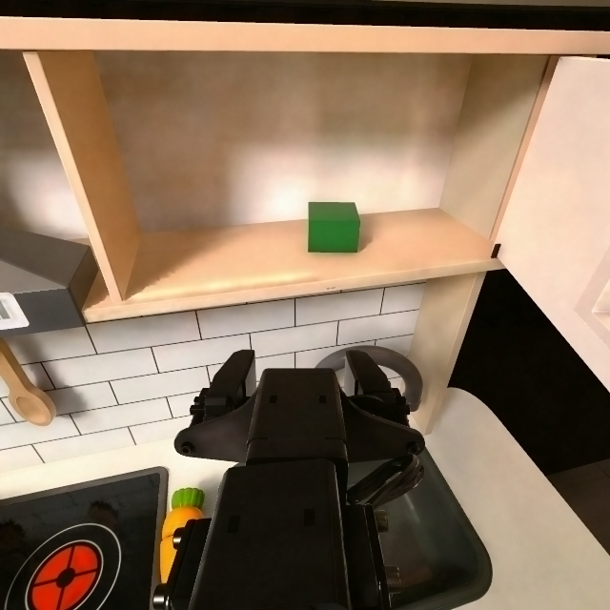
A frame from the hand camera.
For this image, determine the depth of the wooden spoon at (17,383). 319 millimetres
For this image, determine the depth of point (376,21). 895 millimetres
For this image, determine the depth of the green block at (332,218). 261 millimetres
